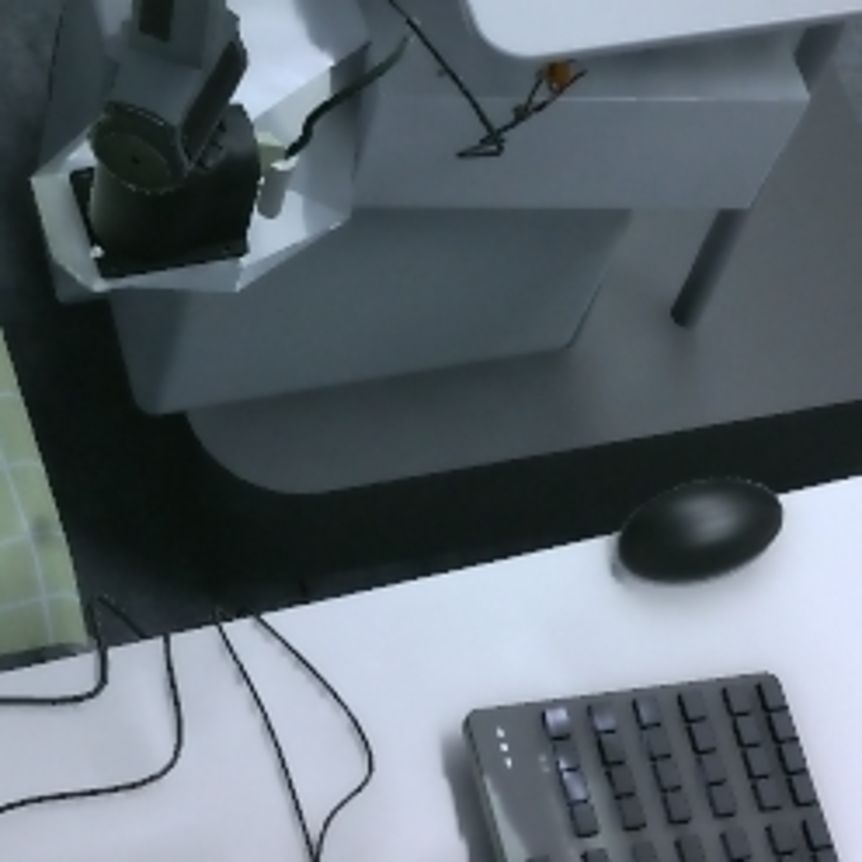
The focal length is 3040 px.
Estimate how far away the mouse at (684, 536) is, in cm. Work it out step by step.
Physical size ≈ 10.5 cm
Edges: (615, 560), (781, 505)
Size in pixels = √((781 - 615)² + (560 - 505)²) = 175 px
Distance = focal length · physical size / size in pixels = 3040 · 10.5 / 175 = 182.4 cm
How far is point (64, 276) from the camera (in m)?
1.834
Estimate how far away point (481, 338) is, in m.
2.434
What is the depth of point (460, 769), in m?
1.714
